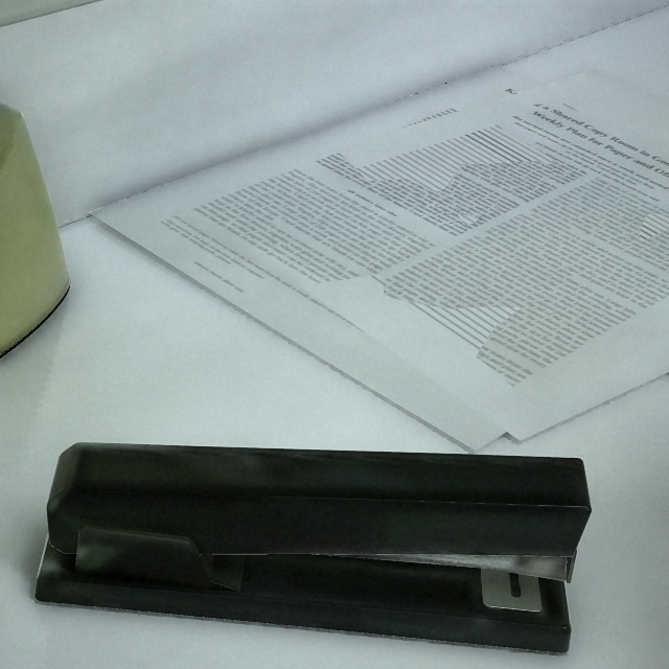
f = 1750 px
Relative to the camera, the spot at 607,112 sits at a depth of 89.6cm.
From the viewpoint of this photo, the printed sheet at pixel 440,358 is 68.7cm away.
From the viewpoint of this photo, the spot at 321,309 is 70.8cm away.
Seen from the camera, the white paper sheet at pixel 592,228 lies at a depth of 79.0cm.
Weighing the spot at 540,534 against the spot at 559,455 for camera distance, the nearer is the spot at 540,534.
The camera is separated from the black stapler at pixel 452,581 by 56.2cm.
By my estimate, the spot at 385,596 is 55.2cm from the camera.
The camera sees the spot at 388,382 at a depth of 67.0cm.
